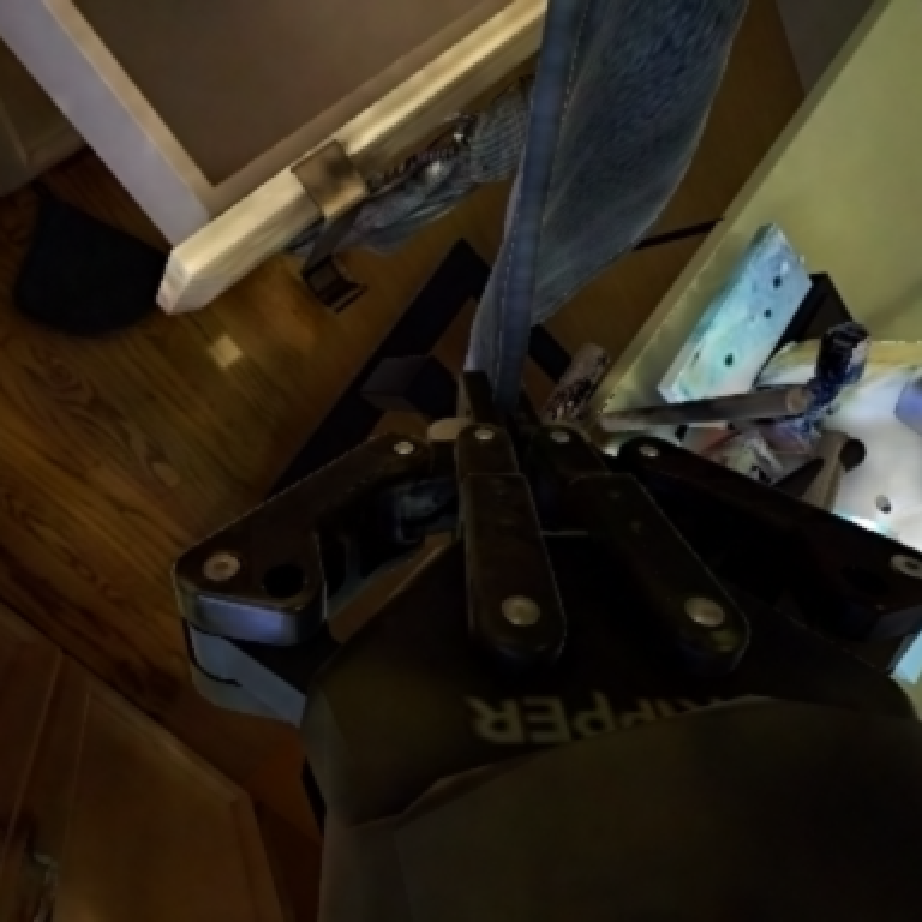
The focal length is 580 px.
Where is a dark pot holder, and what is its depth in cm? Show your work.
Pixel: (82, 284)
Opposite edges: (47, 328), (106, 223)
Size in the image = sqrt((106 - 47)^2 + (328 - 223)^2) = 120 px
True size ≈ 19.2 cm
Depth = focal length * true size / size in the image = 580 * 19.2 / 120 = 92.8 cm
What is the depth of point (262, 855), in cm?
87.8
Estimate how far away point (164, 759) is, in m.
0.88
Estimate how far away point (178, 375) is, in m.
1.01
